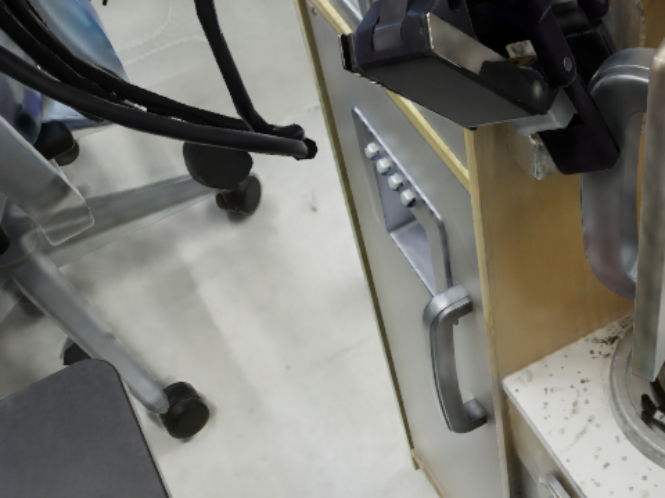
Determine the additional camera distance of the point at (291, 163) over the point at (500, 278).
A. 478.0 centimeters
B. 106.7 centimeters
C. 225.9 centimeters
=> B
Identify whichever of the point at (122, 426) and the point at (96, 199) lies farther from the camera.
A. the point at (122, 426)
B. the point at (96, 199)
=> B
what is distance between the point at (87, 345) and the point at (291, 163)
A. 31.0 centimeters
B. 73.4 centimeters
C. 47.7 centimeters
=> C
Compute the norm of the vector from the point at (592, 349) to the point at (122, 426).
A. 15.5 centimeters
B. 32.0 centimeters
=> B
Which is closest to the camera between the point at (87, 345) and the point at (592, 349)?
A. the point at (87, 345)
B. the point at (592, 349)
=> B
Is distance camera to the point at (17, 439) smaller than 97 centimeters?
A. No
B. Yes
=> B
